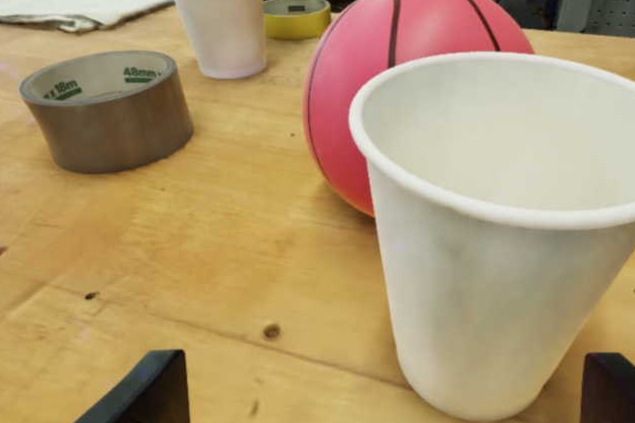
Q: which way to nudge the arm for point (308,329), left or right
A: left
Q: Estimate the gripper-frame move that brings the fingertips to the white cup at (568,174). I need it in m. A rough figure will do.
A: right by 0.06 m, up by 0.04 m and forward by 0.06 m
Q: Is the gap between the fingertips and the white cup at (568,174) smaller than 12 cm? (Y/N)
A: Y
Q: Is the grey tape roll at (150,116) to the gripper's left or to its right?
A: left
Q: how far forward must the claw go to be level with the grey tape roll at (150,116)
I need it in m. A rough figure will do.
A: about 0.19 m
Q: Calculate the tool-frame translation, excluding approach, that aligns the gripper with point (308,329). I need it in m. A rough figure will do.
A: left by 0.03 m and down by 0.03 m
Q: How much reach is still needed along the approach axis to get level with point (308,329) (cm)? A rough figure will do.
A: about 8 cm
